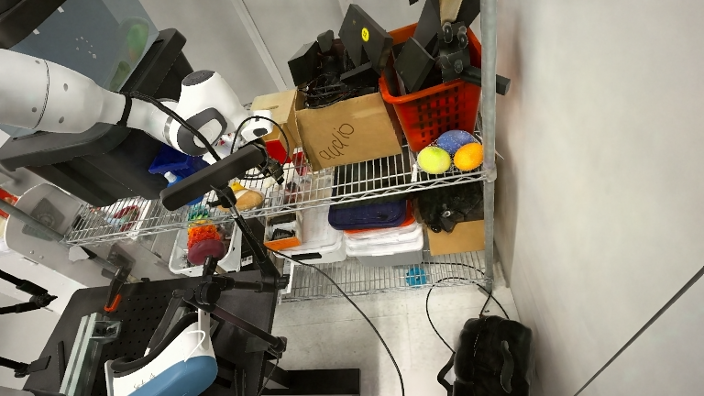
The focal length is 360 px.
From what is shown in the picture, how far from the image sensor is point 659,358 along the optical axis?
0.439m

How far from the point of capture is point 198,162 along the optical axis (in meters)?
1.061

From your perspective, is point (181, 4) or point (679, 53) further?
point (181, 4)

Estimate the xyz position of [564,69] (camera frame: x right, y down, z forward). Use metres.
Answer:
(0.317, -0.192, 0.535)

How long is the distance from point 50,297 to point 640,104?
119.8 centimetres

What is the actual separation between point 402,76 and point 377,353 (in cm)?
105.5

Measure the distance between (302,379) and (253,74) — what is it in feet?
4.740

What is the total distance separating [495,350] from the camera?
92.8 centimetres

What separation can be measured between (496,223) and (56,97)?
53.05 inches

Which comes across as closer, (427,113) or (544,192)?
(544,192)

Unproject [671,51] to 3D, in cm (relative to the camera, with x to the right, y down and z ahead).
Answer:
(28.3, -12.9, 31.8)

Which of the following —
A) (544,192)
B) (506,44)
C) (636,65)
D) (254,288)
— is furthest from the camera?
(506,44)

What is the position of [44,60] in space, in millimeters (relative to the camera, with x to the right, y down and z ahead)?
(-467, -208, 544)

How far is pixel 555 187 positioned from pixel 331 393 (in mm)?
1021

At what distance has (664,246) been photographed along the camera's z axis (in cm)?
38.5

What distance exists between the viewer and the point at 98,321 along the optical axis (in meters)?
0.810

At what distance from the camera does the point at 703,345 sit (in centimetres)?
35.5

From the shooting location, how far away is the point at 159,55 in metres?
1.113

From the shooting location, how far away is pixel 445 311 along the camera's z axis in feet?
4.639

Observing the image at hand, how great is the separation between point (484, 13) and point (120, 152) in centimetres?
95.8

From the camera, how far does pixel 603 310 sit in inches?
22.54

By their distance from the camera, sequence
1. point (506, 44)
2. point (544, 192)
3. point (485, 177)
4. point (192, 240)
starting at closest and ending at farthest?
point (544, 192)
point (506, 44)
point (485, 177)
point (192, 240)

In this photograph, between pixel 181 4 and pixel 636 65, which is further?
pixel 181 4
